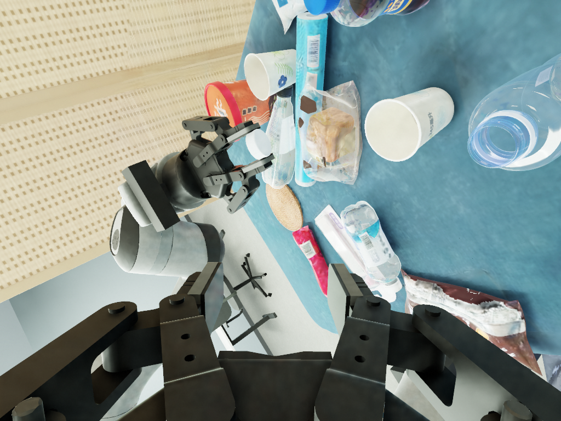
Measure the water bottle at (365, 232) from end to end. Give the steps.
Real size: about 15.9 cm
Edge pixels: (352, 204), (391, 284)
Size in pixels = sqrt((391 - 352)^2 + (284 - 204)^2) = 89 px
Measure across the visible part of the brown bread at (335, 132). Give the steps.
Real size: about 10.0 cm
Edge pixels: (299, 134), (360, 131)
Size in pixels = sqrt((360 - 299)^2 + (134 - 131)^2) = 61 px
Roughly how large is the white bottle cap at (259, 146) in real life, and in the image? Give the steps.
Real size: about 3.0 cm
Edge pixels: (252, 131), (265, 157)
Size in pixels = sqrt((265 - 252)^2 + (157 - 131)^2) = 29 px
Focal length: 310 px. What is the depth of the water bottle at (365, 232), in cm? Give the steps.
Depth = focal length * real size / size in pixels = 310 * 15.9 / 89 = 55.4 cm
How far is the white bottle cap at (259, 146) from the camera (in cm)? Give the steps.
Depth = focal length * real size / size in pixels = 310 * 3.0 / 29 = 32.1 cm
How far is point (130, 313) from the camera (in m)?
0.100
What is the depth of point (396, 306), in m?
0.629
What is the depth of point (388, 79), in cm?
41.4
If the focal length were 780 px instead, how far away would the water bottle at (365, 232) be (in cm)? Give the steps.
Depth = focal length * real size / size in pixels = 780 * 15.9 / 89 = 139.3 cm
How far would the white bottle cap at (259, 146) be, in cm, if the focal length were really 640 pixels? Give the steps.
Depth = focal length * real size / size in pixels = 640 * 3.0 / 29 = 66.2 cm
